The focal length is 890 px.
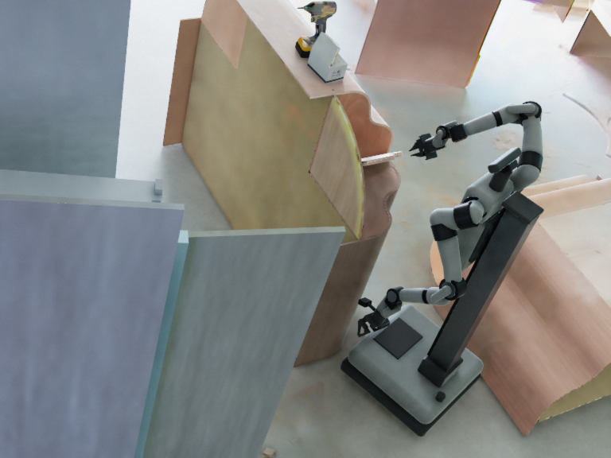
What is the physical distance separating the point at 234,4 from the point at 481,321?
187.0cm

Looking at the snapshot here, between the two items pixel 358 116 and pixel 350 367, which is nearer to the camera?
pixel 358 116

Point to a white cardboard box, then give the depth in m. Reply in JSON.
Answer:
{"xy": [324, 69], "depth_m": 3.478}

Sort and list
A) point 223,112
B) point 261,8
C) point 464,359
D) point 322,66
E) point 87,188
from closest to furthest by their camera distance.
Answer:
point 87,188
point 322,66
point 261,8
point 464,359
point 223,112

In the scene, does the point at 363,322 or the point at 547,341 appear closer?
the point at 363,322

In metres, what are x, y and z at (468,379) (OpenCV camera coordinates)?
(0.735, 0.678, 3.988)

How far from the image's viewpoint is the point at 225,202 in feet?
15.09

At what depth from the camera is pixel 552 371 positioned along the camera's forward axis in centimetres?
393.6

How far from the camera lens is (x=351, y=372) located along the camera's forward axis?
3.98m

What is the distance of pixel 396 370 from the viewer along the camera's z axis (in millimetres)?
3917

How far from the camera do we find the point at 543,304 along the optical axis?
4089mm

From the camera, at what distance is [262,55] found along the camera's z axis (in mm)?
3916

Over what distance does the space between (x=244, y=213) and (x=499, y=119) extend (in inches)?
58.68

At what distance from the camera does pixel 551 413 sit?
4.02 meters

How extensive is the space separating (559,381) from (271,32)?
6.441 ft

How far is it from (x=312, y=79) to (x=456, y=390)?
1.51 m

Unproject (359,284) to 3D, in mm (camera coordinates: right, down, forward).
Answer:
(229, 236, 3781)

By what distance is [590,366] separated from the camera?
389.5cm
